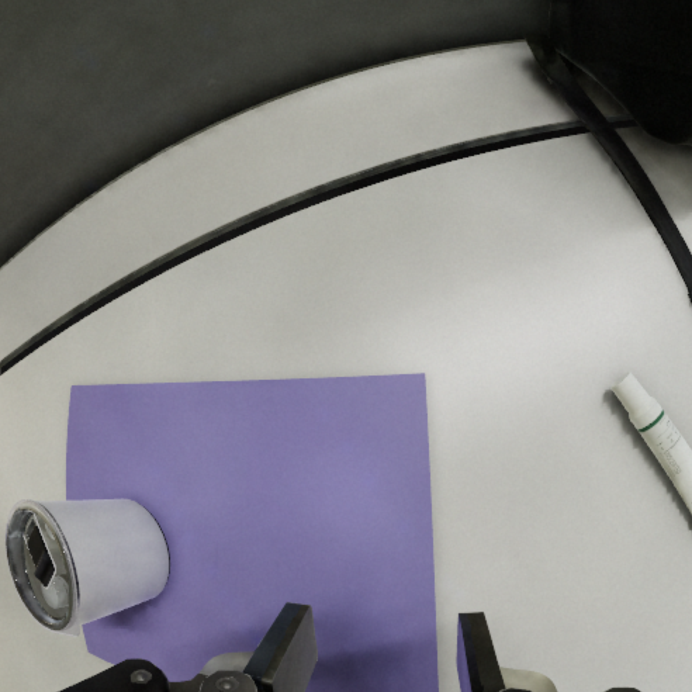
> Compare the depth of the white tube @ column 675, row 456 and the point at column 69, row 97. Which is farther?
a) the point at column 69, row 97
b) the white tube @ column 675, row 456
a
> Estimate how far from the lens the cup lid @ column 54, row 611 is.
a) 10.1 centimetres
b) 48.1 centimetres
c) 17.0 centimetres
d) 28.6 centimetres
c
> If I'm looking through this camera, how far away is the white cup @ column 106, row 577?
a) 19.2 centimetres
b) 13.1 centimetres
a
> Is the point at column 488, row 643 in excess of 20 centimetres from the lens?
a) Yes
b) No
b
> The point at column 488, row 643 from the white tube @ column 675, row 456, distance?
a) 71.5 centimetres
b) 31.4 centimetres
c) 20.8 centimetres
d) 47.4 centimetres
c
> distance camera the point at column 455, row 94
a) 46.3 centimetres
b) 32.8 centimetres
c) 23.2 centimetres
b
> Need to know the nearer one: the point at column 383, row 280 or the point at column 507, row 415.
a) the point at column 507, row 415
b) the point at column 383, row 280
a
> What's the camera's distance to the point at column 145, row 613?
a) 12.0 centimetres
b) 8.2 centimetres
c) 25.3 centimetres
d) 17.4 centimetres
c
